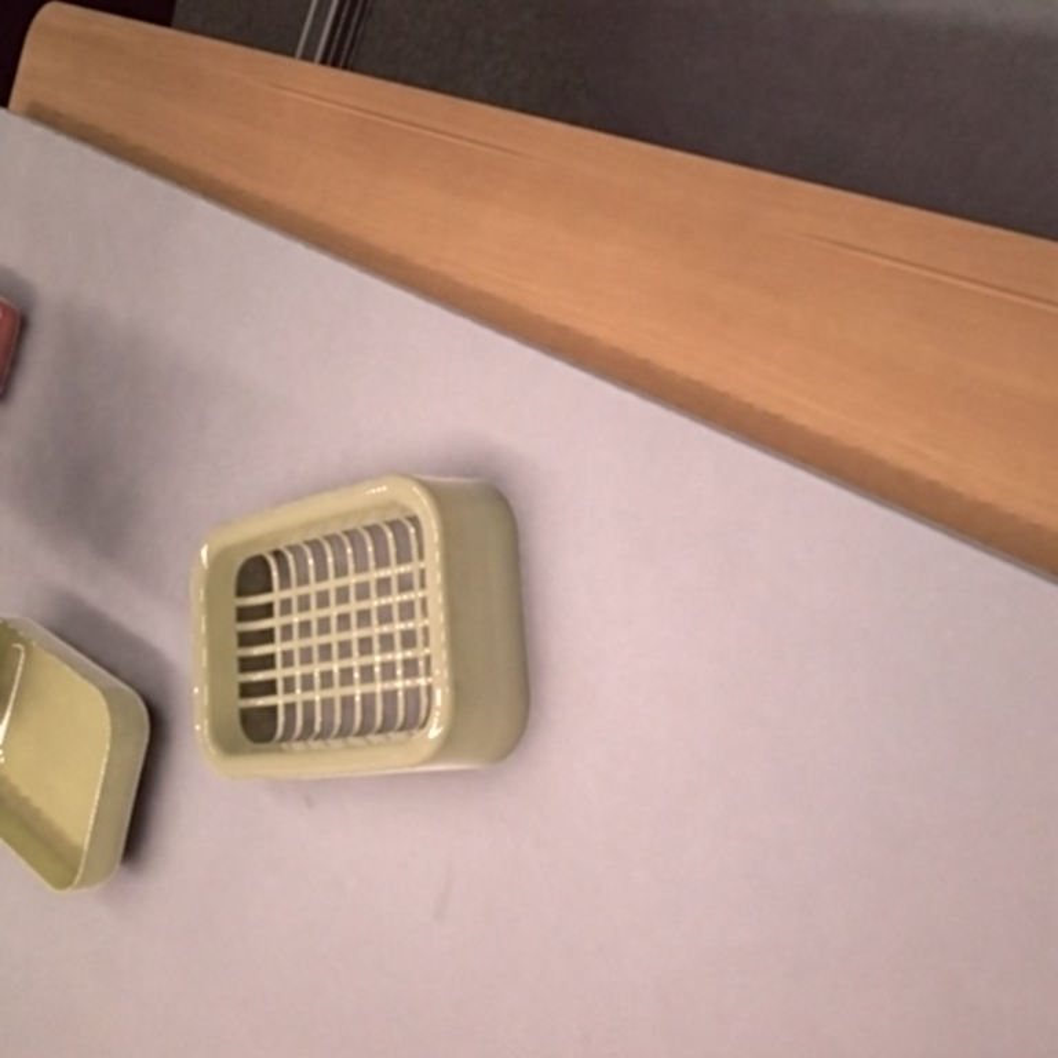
How wide is the light green soap dish at pixel (466, 635), so I know how far to open the claw?

My estimate is 8.6cm.

What's the camera's distance to the light green soap dish at pixel (466, 635)?

About 34.4cm.

